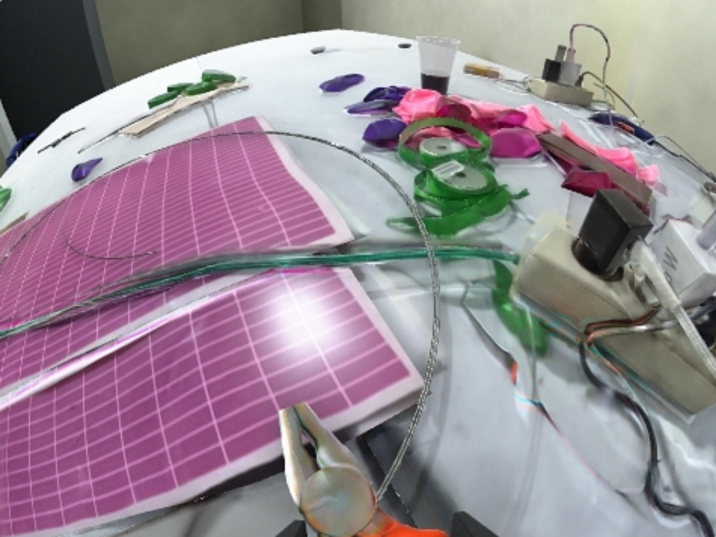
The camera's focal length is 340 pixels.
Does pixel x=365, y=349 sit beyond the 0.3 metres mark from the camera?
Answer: no
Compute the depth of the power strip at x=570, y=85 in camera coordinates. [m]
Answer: approx. 0.54 metres
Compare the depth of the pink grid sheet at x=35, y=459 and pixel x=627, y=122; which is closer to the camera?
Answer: the pink grid sheet at x=35, y=459
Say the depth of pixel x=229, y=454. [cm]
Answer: approx. 12 centimetres
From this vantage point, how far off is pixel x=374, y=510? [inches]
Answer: approx. 3 inches
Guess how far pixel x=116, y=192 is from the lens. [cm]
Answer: approx. 32 centimetres
